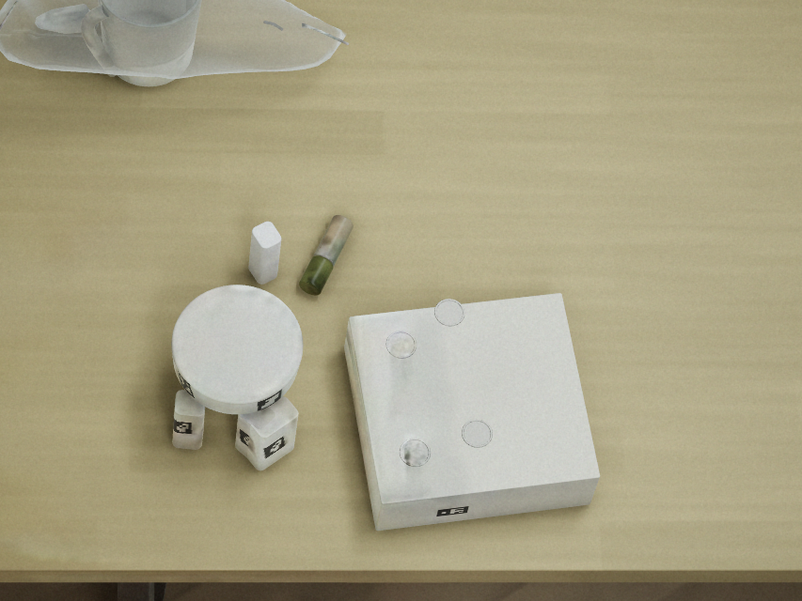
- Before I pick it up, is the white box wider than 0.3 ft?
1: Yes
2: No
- 1: Yes
